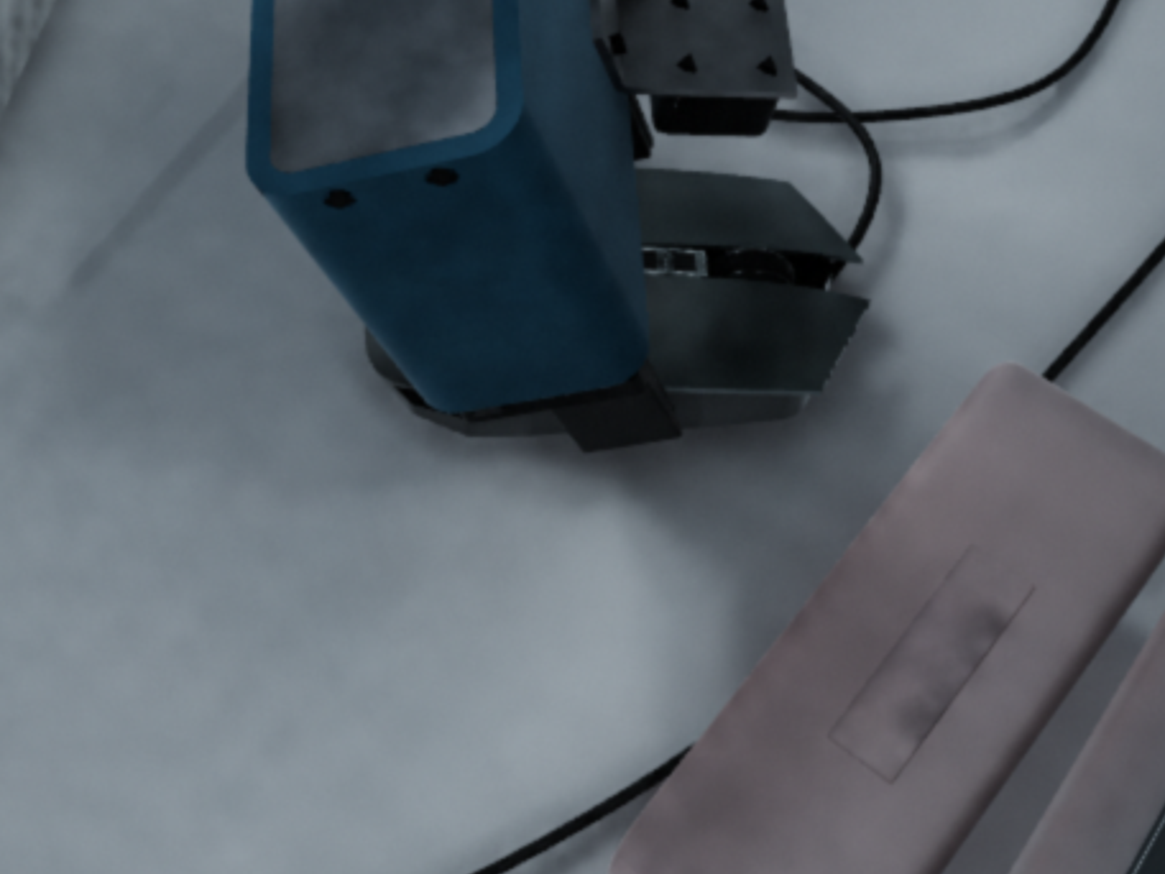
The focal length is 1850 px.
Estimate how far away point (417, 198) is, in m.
0.292
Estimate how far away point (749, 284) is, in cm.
43.6
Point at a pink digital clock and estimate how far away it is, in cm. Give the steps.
Location: (816, 734)
Edge pixels: (799, 611), (1011, 775)
Size in the image = sqrt((1011 - 799)^2 + (775 - 611)^2) = 268 px
Actual size: about 4.6 cm
Depth = focal length * actual size / size in the image = 1850 * 4.6 / 268 = 31.8 cm
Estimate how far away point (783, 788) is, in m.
0.328
